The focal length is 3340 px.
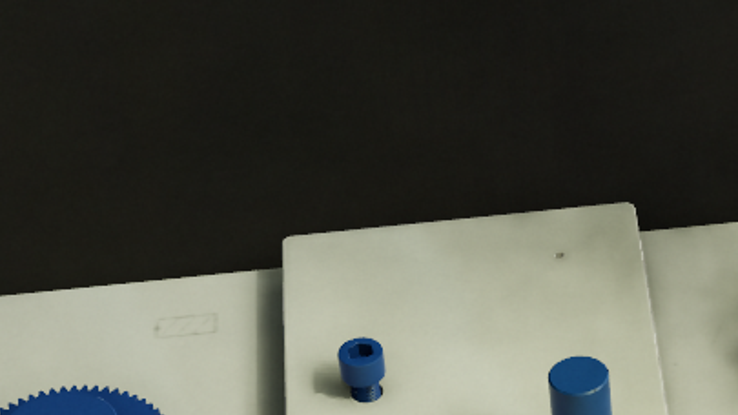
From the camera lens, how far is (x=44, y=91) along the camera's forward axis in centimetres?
110.1

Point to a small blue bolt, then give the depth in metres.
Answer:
[361, 363], 0.920 metres

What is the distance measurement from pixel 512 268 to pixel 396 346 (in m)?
0.046

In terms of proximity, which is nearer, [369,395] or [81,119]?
[369,395]

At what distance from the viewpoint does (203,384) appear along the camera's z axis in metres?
0.964

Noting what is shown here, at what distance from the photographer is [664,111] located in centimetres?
105.7

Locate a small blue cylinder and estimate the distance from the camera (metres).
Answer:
[585, 381], 0.872 metres

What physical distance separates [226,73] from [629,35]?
5.22 inches

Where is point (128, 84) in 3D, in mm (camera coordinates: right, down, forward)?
(-79, -40, 1099)

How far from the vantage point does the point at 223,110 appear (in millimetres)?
1082

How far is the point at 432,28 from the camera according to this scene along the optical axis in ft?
3.633

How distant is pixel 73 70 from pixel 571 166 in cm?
17.8

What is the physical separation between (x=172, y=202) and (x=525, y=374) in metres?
0.162

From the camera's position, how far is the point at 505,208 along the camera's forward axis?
102.6cm

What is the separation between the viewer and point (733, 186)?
1.023m

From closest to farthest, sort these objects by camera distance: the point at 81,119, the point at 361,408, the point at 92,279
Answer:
the point at 361,408 → the point at 92,279 → the point at 81,119

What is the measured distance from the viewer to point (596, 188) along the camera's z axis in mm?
1029

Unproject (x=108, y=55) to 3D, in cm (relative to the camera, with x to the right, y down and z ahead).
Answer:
(-8.7, -5.1, 111.4)
